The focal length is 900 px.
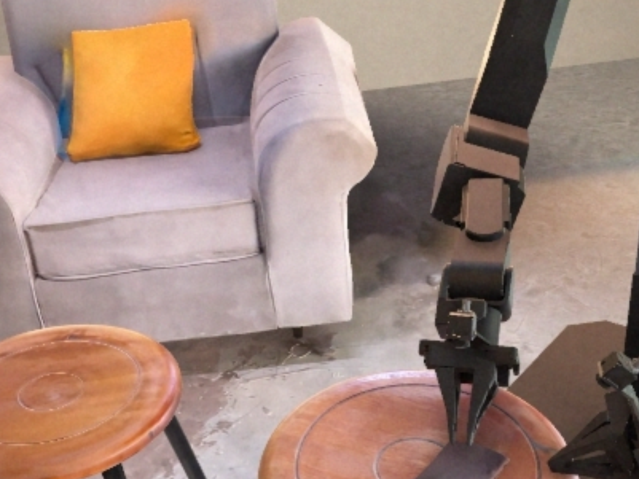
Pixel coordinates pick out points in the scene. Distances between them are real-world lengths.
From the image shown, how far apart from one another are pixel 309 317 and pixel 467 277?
1.352 meters

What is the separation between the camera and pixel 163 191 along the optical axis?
226.5cm

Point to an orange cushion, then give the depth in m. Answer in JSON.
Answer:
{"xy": [139, 109], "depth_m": 2.471}

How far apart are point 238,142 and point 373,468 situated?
1694mm

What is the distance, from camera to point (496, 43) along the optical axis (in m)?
1.251

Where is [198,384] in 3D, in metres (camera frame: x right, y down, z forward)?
(-0.320, 0.383, 2.360)

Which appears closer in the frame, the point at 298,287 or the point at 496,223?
the point at 496,223

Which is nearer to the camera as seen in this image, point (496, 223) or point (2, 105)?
point (496, 223)

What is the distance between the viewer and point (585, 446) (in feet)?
2.913

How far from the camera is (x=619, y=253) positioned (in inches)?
108.66

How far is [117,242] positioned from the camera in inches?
85.93

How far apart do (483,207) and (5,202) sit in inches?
55.35

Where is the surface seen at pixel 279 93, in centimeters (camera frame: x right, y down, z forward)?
(-10.0, -36.4, 227.0)

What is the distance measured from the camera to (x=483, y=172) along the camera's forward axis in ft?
3.753

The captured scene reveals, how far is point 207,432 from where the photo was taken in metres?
2.187

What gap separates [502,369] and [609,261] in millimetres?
1879

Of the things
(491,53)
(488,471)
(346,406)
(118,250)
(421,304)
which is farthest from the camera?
(421,304)

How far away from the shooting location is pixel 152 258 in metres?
2.221
